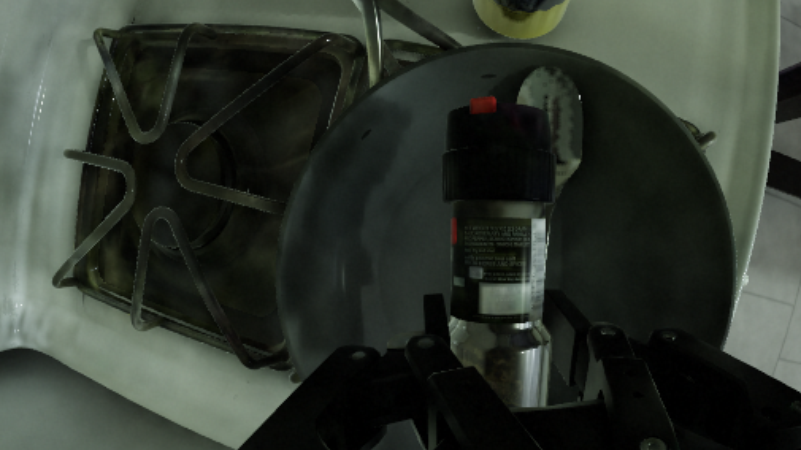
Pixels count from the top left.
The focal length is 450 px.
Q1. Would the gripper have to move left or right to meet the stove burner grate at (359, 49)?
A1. left

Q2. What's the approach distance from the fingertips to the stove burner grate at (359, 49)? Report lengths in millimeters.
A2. 120 mm

